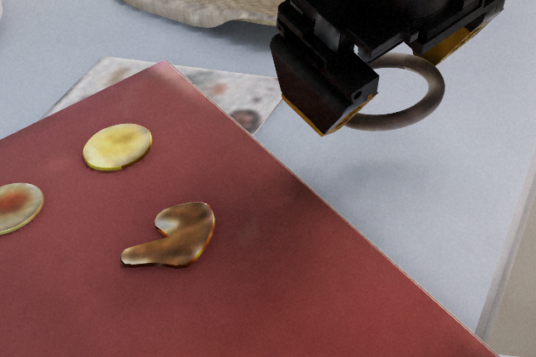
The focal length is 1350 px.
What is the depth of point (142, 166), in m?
0.832
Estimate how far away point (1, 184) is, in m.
0.838
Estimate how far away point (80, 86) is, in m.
0.943
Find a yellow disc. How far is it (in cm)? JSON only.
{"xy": [114, 147], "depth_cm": 84.8}
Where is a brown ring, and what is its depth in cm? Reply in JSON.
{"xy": [418, 108], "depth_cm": 76.4}
